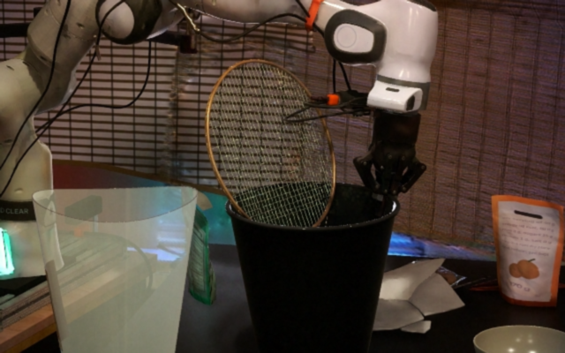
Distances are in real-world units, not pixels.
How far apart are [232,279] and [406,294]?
38.7cm

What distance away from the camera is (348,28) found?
320.3 centimetres

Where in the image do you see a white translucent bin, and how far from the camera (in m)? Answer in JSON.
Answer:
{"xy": [93, 271], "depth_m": 2.978}

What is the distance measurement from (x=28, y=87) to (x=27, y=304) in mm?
385

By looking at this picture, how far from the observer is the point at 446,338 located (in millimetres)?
3402

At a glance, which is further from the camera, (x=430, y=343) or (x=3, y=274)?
(x=3, y=274)

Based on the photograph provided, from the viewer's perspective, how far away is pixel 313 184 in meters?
3.285

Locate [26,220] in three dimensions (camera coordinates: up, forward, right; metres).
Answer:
(-0.078, 3.596, -0.459)

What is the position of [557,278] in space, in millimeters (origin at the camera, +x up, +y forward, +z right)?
(-180, 3554, 486)

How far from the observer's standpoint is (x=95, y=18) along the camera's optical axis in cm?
335.9

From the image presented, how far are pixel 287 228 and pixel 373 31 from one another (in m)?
0.355

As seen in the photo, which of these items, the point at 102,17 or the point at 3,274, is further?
the point at 3,274

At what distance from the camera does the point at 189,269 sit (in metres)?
3.608

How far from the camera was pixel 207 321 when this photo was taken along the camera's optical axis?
11.439 ft

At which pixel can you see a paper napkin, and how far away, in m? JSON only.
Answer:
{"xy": [398, 289], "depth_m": 3.513}

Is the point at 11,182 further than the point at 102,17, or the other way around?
the point at 11,182

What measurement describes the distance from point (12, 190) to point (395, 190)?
2.433 feet

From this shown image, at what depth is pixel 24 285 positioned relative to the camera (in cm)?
356.8

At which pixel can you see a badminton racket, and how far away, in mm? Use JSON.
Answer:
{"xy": [269, 63], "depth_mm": 3278}

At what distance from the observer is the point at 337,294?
3.132 meters
